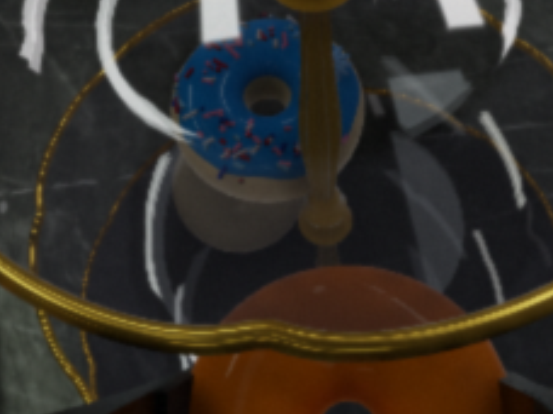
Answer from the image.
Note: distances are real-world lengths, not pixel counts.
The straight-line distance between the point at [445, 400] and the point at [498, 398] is 1.1 centimeters.
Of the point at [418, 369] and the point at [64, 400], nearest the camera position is the point at [418, 369].
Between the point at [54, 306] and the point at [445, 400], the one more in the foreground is the point at [54, 306].
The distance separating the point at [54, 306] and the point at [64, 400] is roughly 27.3 centimeters.
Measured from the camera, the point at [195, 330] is 7.1 centimeters away.
